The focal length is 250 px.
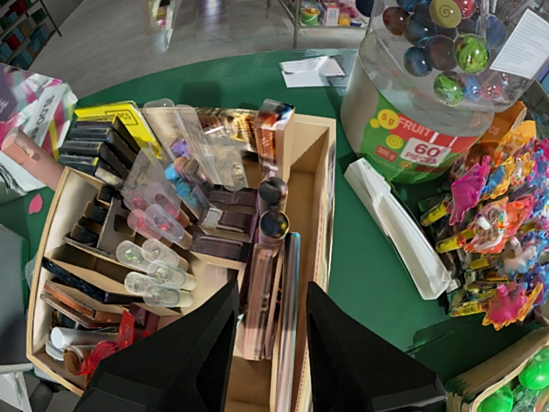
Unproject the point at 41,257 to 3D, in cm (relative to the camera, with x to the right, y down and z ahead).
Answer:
(-21.3, 4.7, 15.7)

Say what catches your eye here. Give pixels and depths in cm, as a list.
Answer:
- dark-capped tube (274, 226): 15.3 cm
- lip balm (174, 229): 19.8 cm

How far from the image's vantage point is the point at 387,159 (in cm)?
25.3

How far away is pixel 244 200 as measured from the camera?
0.21 m

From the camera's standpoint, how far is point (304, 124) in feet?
0.68

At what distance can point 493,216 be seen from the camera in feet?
0.50

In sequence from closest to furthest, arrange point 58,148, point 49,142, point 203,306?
1. point 203,306
2. point 49,142
3. point 58,148

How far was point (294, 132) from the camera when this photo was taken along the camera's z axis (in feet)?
0.71

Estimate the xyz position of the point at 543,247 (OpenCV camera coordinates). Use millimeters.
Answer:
(231, 35, 124)

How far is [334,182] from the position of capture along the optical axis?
0.18 meters

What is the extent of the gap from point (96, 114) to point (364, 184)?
277mm

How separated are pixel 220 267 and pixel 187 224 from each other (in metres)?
0.06

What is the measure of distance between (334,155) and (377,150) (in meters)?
0.09

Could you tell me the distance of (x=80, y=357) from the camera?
4.78 inches

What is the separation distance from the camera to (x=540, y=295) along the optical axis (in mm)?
117

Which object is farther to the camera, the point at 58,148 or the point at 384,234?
the point at 58,148

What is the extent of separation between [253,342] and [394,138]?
0.712ft

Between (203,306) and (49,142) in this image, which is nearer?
(203,306)
